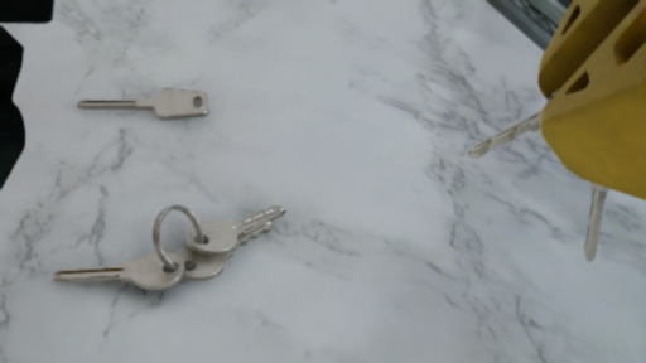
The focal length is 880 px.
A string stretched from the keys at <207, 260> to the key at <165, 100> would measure 104 mm.
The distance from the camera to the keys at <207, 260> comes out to 276 mm.
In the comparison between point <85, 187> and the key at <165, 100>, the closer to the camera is point <85, 187>.
